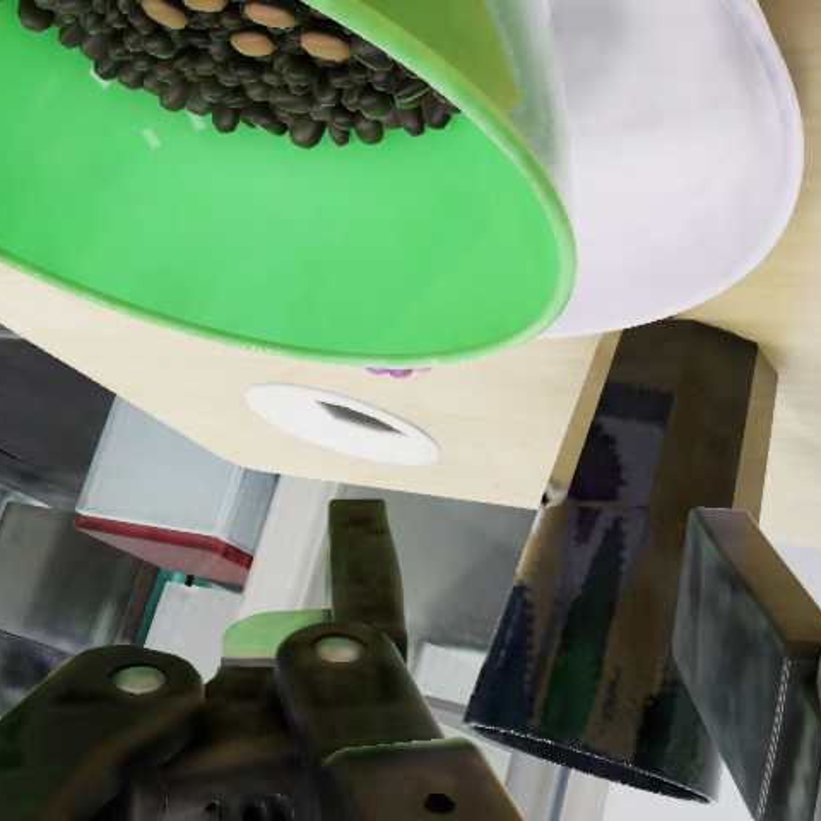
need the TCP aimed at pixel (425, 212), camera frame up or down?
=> Move up in the image.
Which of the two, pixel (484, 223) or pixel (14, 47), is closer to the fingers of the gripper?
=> pixel (484, 223)
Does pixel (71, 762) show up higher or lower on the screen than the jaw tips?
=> In the photo, pixel (71, 762) appears lower than the jaw tips.
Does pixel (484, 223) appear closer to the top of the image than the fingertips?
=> Yes.
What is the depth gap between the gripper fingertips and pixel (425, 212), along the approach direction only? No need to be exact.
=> Pixel (425, 212) is 12 centimetres ahead.
